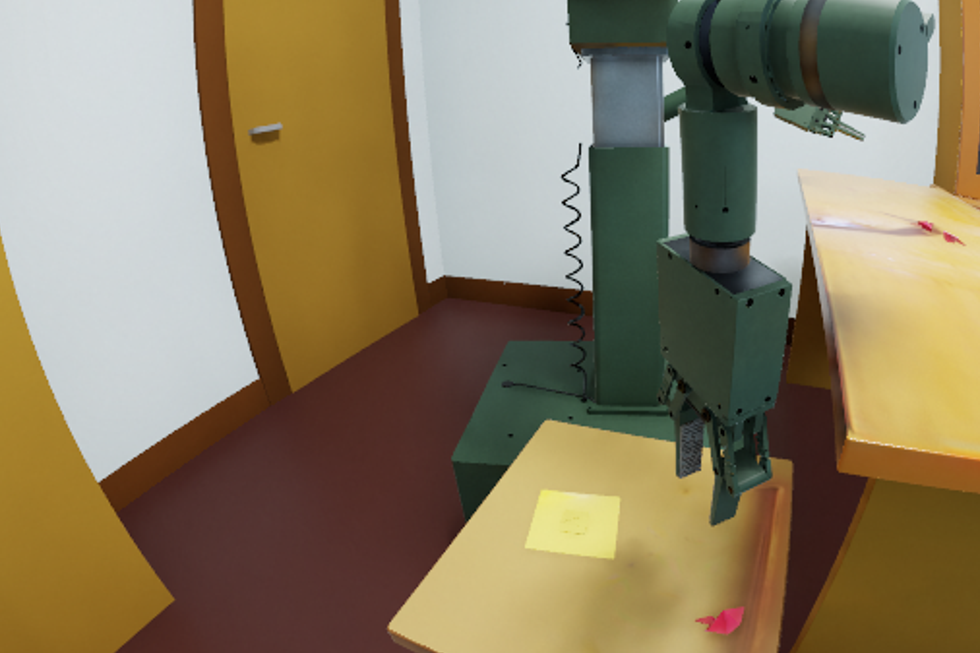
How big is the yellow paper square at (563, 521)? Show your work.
Real span: about 10.0 cm
Opposite edges: (532, 518), (617, 528)
Span in the image = sqrt((617 - 532)^2 + (528 - 518)^2) = 86 px
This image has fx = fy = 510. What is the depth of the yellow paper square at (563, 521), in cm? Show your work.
Depth = focal length * real span / span in the image = 510 * 10.0 / 86 = 59.3 cm
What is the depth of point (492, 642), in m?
0.43
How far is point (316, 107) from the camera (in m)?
1.67
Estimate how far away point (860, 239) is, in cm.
63.7
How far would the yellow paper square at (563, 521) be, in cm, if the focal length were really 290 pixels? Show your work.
Depth = focal length * real span / span in the image = 290 * 10.0 / 86 = 33.7 cm
